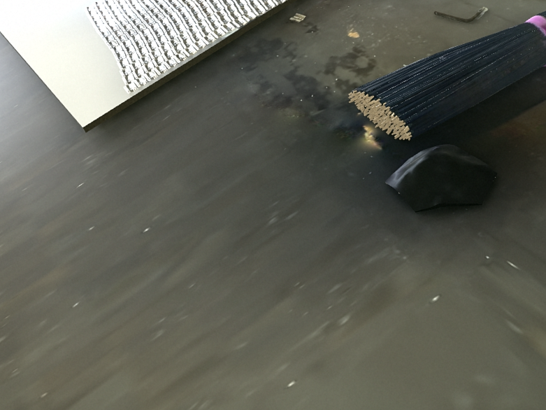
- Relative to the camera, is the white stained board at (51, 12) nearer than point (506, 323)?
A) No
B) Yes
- A
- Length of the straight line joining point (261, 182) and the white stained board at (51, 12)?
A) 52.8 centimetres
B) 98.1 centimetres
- A
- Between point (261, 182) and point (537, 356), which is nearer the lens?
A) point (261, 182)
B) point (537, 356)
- B
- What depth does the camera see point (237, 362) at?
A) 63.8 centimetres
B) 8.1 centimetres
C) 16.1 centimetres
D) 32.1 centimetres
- A
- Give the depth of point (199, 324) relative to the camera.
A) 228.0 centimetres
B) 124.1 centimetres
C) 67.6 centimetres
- C
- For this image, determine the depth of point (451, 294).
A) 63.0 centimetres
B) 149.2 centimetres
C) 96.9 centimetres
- A
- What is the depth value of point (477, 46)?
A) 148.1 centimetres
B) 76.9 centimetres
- B
